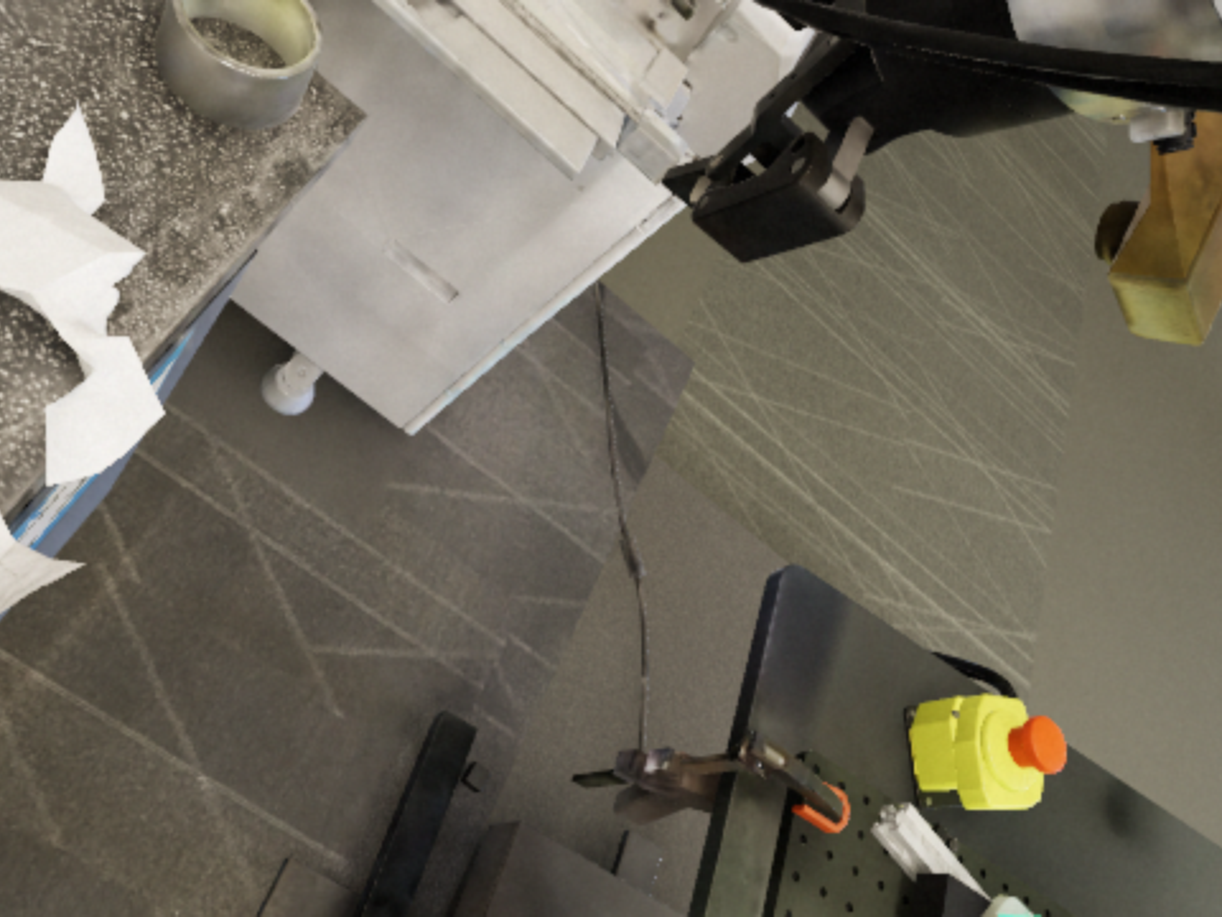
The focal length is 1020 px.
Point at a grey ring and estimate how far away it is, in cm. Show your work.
Pixel: (296, 39)
Opposite edges: (158, 64), (315, 64)
Size in the image = 315 - 158 = 157 px
True size ≈ 8.9 cm
Depth = focal length * true size / size in the image = 1020 * 8.9 / 157 = 57.8 cm
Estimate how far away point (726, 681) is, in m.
1.782
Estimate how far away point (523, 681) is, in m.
1.571
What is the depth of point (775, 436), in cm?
207.6
